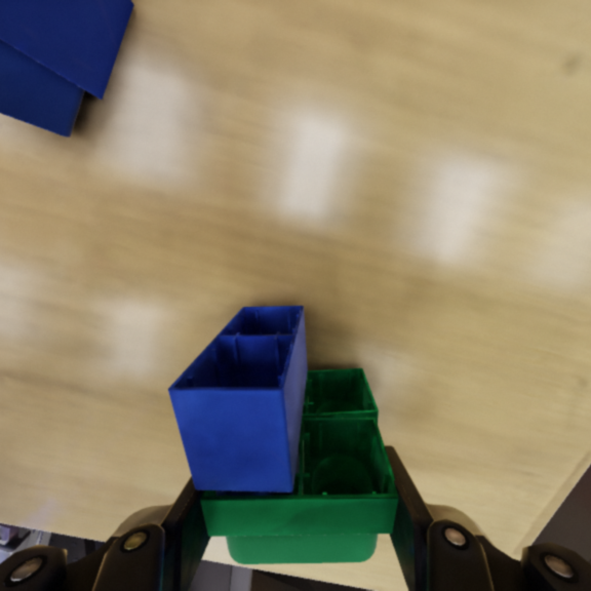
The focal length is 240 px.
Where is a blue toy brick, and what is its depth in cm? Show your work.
Location: (247, 369)
Edges: (238, 313), (238, 495)
Size in the image = 495 - 313 = 182 px
Physical size ≈ 6.7 cm
Depth = focal length · physical size / size in the image = 240 · 6.7 / 182 = 8.8 cm
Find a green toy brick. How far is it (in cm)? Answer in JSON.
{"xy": [265, 527], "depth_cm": 8.0}
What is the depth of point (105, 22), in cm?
9.0
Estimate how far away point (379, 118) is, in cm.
10.6
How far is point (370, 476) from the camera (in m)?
0.099
